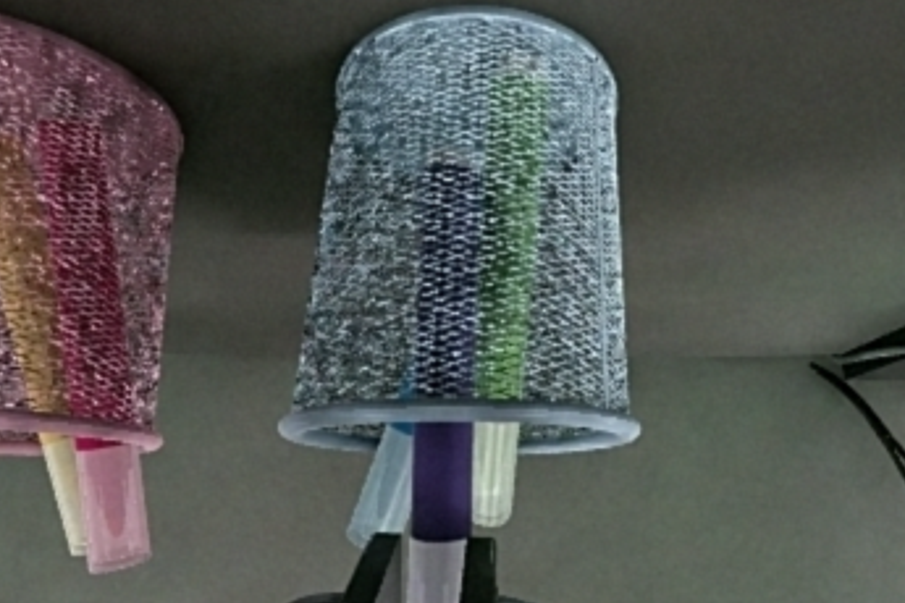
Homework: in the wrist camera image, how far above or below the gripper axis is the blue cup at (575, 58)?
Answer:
Estimate: 13.1 centimeters up.
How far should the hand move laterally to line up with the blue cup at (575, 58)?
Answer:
It comes to 3.5 centimeters to the right.
